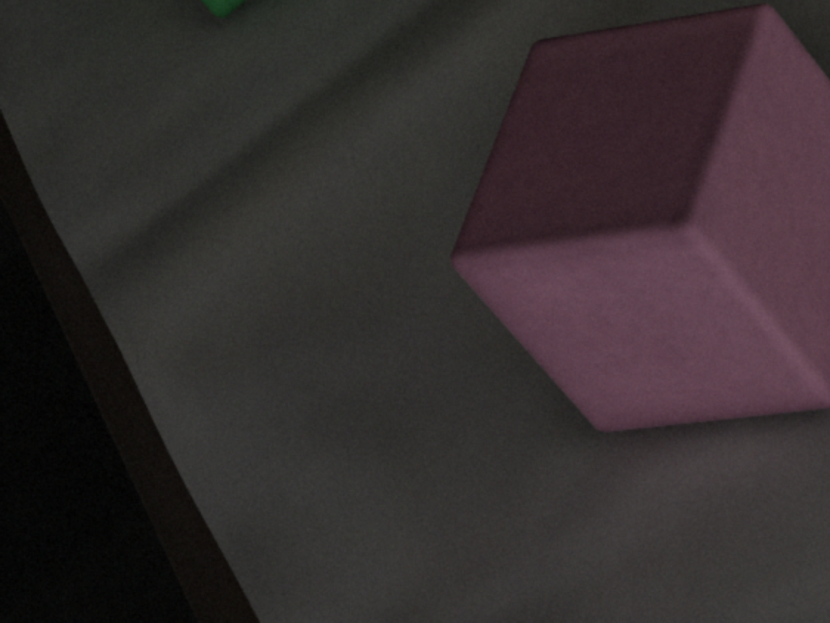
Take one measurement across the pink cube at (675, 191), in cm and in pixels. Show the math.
Real size ≈ 8.5 cm
Endpoints: (657, 20), (700, 421)
Size in pixels = sqrt((700 - 657)^2 + (421 - 20)^2) = 403 px
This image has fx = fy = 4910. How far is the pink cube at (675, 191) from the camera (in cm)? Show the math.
Distance from the camera = focal length * real size / size in pixels = 4910 * 8.5 / 403 = 103.6 cm
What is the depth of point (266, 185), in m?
1.178
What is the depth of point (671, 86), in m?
1.020
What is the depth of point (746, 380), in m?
1.024
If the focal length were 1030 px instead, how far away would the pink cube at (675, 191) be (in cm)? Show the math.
Distance from the camera = focal length * real size / size in pixels = 1030 * 8.5 / 403 = 21.7 cm
